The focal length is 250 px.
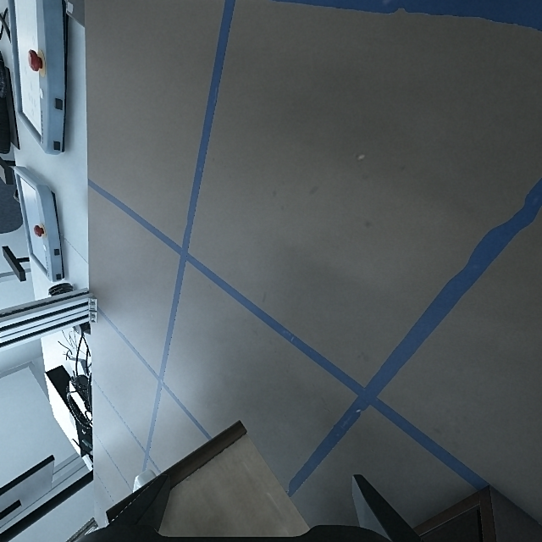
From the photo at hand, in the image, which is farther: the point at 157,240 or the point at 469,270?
the point at 157,240

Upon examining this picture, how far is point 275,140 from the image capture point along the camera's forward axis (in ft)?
0.657

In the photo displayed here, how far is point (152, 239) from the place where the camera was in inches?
12.98

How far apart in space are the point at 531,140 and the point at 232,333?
0.269 meters

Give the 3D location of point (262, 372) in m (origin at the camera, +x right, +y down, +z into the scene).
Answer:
(-0.009, 0.108, 0.271)

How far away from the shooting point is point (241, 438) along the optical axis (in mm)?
158

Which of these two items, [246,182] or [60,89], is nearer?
[246,182]

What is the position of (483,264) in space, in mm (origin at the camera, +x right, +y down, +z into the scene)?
(122, -4, 145)

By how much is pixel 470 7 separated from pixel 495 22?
0.58 inches

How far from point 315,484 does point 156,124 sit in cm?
41.9

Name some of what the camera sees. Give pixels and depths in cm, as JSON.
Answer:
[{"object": "screen", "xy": [38, 482], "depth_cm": 93.7}, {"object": "pendant", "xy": [36, 234], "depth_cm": 68.9}, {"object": "black cables", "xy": [84, 424], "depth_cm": 74.0}]

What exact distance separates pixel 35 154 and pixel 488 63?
96.7 cm

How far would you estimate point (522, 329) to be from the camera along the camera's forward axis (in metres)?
0.143

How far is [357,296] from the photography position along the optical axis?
192 millimetres

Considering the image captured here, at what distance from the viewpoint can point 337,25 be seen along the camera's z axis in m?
0.159

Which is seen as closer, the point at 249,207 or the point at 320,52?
the point at 320,52

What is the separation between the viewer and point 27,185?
71.7 cm

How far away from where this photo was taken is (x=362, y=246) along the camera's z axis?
0.597 feet
